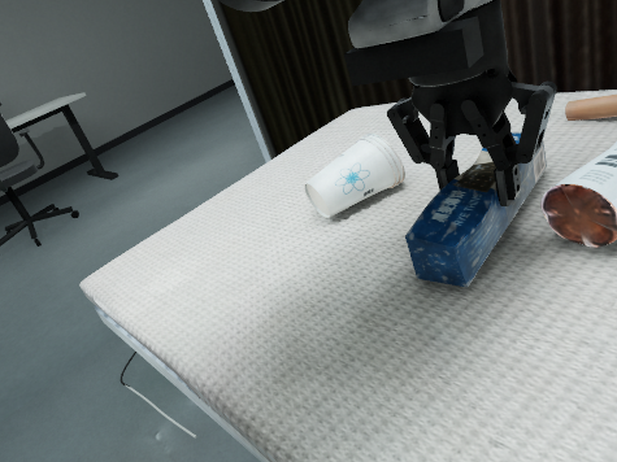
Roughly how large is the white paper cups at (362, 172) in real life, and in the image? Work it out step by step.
Actual span ≈ 11.8 cm
Edges: (313, 205), (395, 150)
Apparent span = √((395 − 313)² + (205 − 150)²) = 99 px
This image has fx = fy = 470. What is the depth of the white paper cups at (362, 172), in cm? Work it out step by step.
Distance from the camera = focal length × actual span / apparent span = 470 × 11.8 / 99 = 56.0 cm
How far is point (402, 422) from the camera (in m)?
0.29
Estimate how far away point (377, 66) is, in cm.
33.6
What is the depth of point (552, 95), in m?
0.35
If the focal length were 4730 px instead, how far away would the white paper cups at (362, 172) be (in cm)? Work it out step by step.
Distance from the camera = focal length × actual span / apparent span = 4730 × 11.8 / 99 = 563.8 cm
